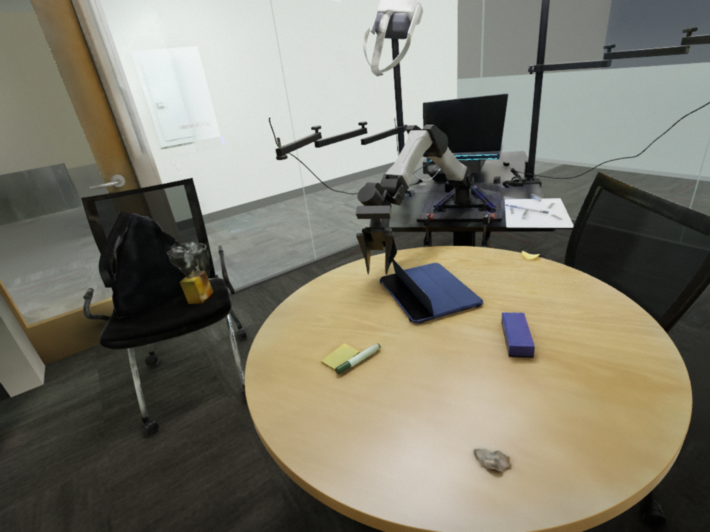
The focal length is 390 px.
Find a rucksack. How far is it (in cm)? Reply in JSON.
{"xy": [137, 249], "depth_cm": 161.6}
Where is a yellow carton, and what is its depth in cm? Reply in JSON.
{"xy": [202, 291], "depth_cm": 166.3}
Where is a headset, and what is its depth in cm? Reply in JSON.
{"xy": [389, 15], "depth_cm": 144.8}
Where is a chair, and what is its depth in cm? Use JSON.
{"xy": [143, 327], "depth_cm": 154.8}
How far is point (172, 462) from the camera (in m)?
1.523
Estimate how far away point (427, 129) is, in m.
1.173
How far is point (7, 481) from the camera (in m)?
1.528
